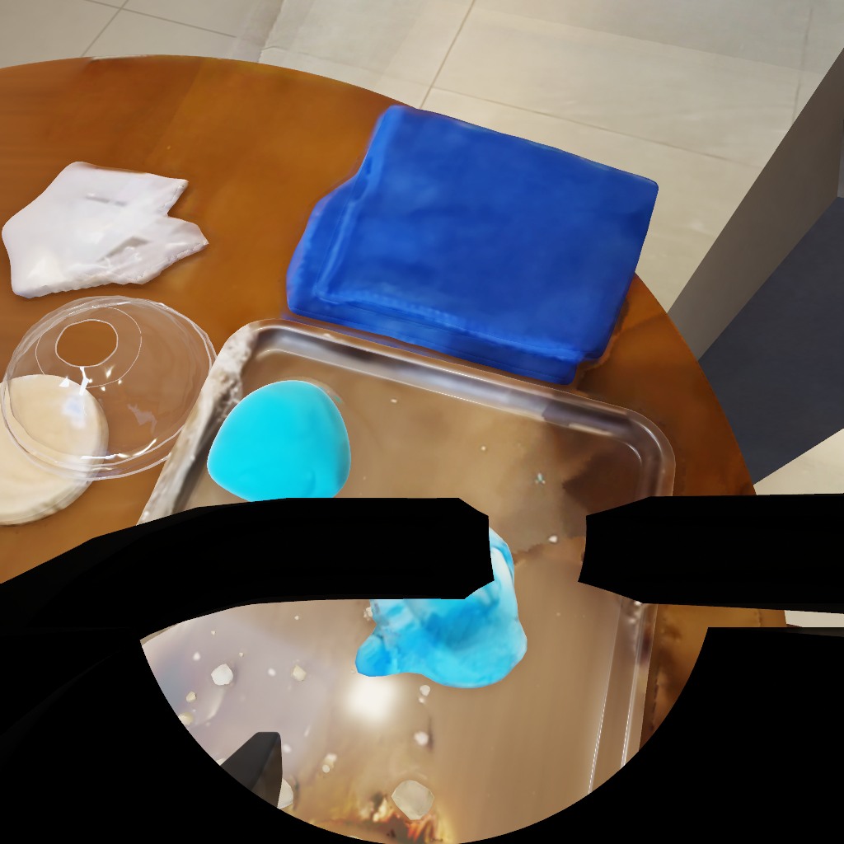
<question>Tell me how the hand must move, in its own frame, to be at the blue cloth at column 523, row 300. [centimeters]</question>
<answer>3.8 cm to the right, then 8.1 cm up, then 20.5 cm forward.</answer>
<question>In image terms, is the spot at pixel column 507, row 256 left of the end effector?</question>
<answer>No.</answer>
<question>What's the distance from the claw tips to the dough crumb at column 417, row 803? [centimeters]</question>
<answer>12.4 cm.</answer>
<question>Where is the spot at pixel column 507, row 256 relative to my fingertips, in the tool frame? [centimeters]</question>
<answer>3.1 cm to the right, then 10.2 cm up, then 21.9 cm forward.</answer>
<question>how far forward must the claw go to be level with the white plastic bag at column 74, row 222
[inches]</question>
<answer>8.8 in.</answer>
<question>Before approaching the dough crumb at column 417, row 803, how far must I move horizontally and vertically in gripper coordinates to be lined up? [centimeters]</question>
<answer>1.2 cm to the left, then 8.8 cm down.</answer>
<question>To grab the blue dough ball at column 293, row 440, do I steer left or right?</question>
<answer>Left.</answer>
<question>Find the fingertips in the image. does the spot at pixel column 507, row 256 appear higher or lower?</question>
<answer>Higher.</answer>
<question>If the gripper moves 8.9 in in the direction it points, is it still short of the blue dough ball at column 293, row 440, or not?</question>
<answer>No.</answer>
